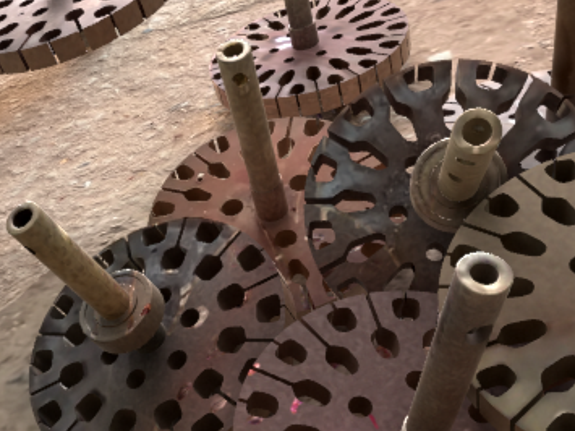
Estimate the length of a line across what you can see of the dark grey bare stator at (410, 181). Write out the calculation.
Physical span ≈ 12.4 cm
Edges: (315, 264), (526, 82)
Span in the image = √((526 - 315)² + (264 - 82)²) = 279 px
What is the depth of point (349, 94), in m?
0.533
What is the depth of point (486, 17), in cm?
60.3
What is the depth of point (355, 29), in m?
0.573
